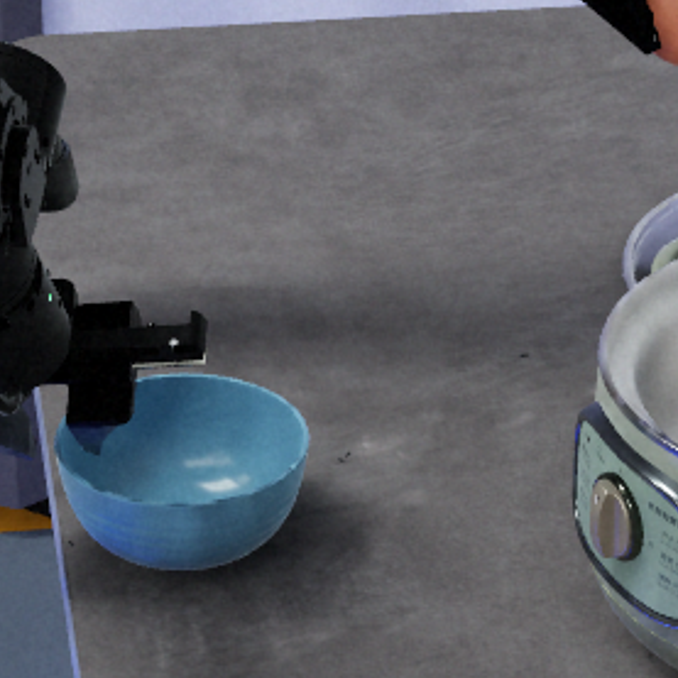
distance from the spot at 400,483 to the blue bowl @ 150,476 - 12 centimeters
distance camera to the spot at 647,101 - 255 centimeters
the blue bowl @ 150,476 distance from viewpoint - 219 centimeters
sensor-to-spot at 400,483 distance - 220 centimeters
less depth (the spot at 669,81 vs the spot at 649,591) - The spot at 649,591
camera-to-spot at 248,620 distance - 210 centimeters
